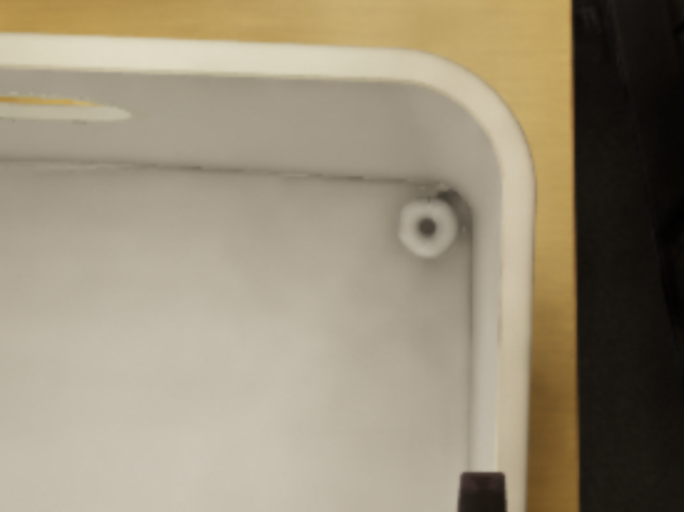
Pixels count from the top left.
**Question:** Checking: how far is the spot at pixel (575, 38) from my camera right now in inches?
**Answer:** 42.6

**Question:** If I'm looking through this camera, how far away is the spot at pixel (471, 510) in inches?
**Answer:** 5.7

**Question:** What is the depth value of the spot at pixel (662, 279) in inches?
**Answer:** 41.1

**Question:** I want to know how far the spot at pixel (662, 279) is from the spot at pixel (575, 38). In inches, please.
**Answer:** 10.7

**Question:** Distance of the spot at pixel (647, 28) from the lens in inches?
**Answer:** 41.0

**Question:** Distance between the spot at pixel (647, 28) and the spot at pixel (1, 294) please
In inches, please.
**Answer:** 32.8

**Question:** The spot at pixel (277, 75) — depth in inches?
**Answer:** 8.2

**Question:** How far are the spot at pixel (277, 75) and the spot at pixel (227, 6) from each other in inches?
**Answer:** 6.9

